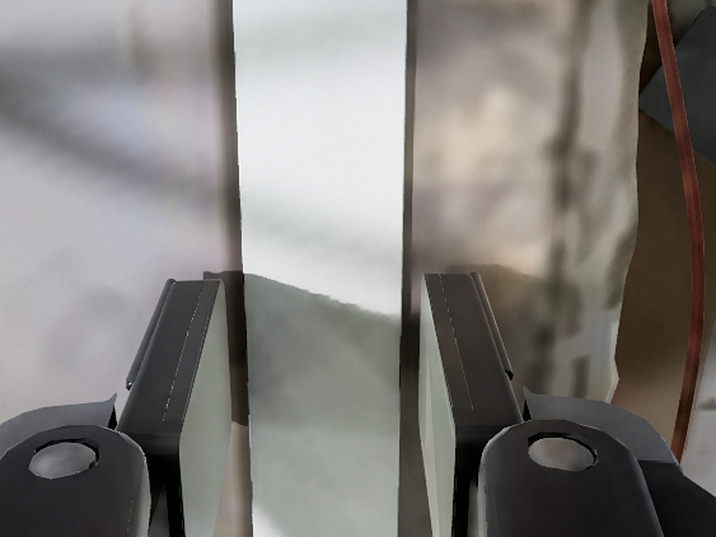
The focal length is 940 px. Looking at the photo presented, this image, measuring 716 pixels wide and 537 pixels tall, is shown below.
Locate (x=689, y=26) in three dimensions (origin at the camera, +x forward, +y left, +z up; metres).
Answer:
(0.947, -0.331, 0.242)

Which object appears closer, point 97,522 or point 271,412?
point 97,522

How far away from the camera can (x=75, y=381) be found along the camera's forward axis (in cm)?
12.3

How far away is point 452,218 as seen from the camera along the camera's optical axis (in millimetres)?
115

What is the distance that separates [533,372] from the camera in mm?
123

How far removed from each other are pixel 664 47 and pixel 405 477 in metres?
0.472

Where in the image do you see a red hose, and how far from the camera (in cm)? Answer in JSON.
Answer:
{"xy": [689, 373], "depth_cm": 53.1}

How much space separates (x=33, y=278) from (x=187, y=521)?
0.155ft

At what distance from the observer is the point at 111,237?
11.5 centimetres

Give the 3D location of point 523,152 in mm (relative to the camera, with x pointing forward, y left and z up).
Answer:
(112, -20, 14)

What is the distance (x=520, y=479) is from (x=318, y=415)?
0.190 feet

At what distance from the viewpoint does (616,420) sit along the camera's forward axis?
0.279 ft

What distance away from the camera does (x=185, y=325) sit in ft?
0.325

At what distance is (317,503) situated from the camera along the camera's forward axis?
12.8 cm

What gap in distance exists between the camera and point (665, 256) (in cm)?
103.6

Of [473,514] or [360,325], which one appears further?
[360,325]

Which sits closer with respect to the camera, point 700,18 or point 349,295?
point 349,295

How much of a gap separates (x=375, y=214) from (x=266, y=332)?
0.068 ft
